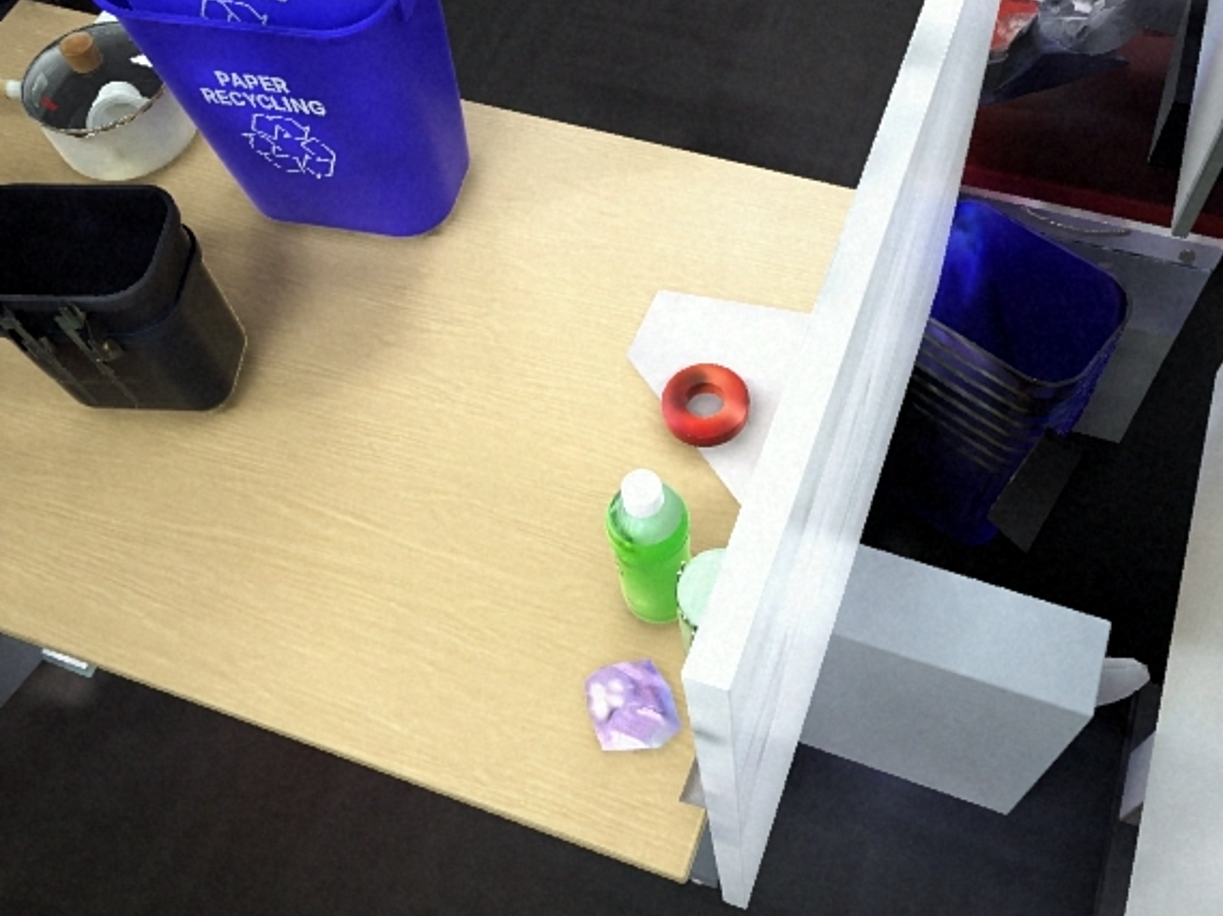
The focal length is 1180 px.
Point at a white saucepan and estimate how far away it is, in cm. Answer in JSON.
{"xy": [170, 136], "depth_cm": 132.7}
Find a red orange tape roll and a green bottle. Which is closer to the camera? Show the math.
Red orange tape roll: at (734, 396), depth ≈ 113.7 cm
Green bottle: at (643, 508), depth ≈ 88.4 cm
Depths: 88.4 < 113.7
Closer to the camera: green bottle
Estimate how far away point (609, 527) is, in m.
0.923
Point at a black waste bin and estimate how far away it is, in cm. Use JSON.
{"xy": [190, 353], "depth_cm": 109.3}
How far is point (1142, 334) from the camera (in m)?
1.684
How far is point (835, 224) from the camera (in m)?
1.257
